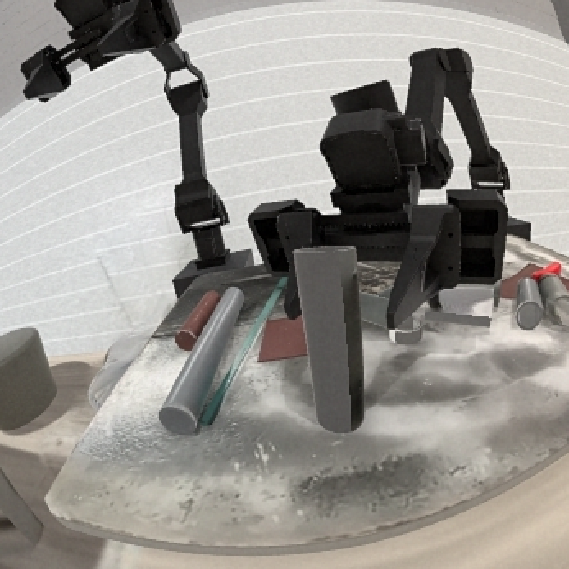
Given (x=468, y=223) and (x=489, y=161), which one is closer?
(x=468, y=223)

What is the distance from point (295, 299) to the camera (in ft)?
0.558

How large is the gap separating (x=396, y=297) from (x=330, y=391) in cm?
5.7

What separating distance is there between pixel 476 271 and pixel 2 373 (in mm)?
853

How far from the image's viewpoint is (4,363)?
1.546 feet

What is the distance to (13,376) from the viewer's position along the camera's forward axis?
49.2 cm

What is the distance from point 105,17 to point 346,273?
1.147 ft

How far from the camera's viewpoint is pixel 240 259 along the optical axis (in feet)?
1.911

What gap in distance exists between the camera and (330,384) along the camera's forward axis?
0.482 ft

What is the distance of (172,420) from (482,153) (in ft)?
2.132

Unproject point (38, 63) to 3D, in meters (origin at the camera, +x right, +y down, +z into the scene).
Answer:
(-0.253, -0.229, 0.181)

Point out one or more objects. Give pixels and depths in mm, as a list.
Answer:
- teal green strip (240, 359): 245 mm
- long grey pipe (186, 384): 185 mm

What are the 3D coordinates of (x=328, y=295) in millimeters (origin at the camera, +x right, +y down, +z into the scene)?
(19, 5, 131)

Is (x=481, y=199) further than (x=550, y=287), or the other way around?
(x=550, y=287)

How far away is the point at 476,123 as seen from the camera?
16.50 inches

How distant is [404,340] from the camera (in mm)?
223

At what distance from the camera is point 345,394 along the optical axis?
5.79 inches

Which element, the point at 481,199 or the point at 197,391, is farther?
the point at 197,391
